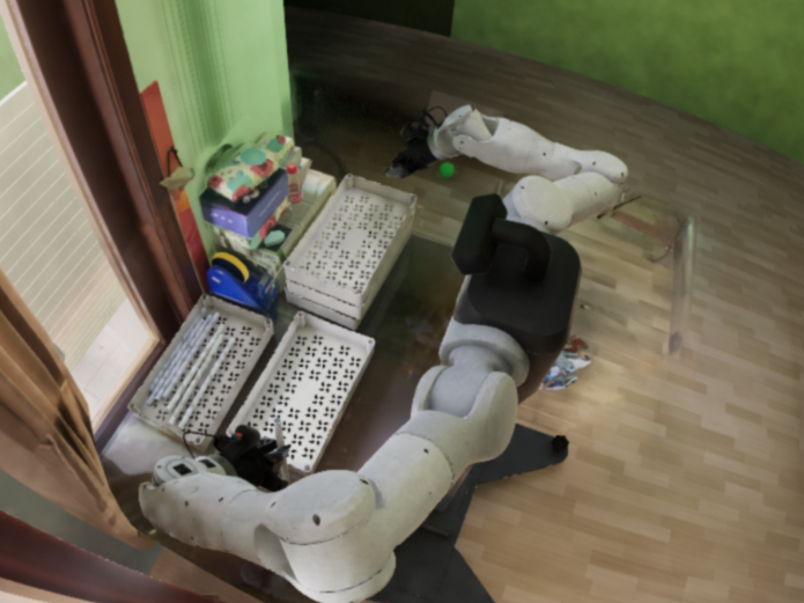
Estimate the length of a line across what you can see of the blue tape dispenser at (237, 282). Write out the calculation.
Real span ~ 18.3 cm
Edges: (207, 272), (275, 296)
Span in pixels = sqrt((275 - 207)**2 + (296 - 272)**2) = 72 px
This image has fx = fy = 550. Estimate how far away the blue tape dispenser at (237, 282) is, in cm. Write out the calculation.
Distance = focal length * real span / span in pixels = 550 * 18.3 / 72 = 139.8 cm
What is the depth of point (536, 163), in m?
1.099
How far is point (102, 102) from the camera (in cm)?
86.6
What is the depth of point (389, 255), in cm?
132.8
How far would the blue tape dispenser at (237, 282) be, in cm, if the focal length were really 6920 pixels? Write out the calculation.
Distance = focal length * real span / span in pixels = 6920 * 18.3 / 72 = 1758.8 cm
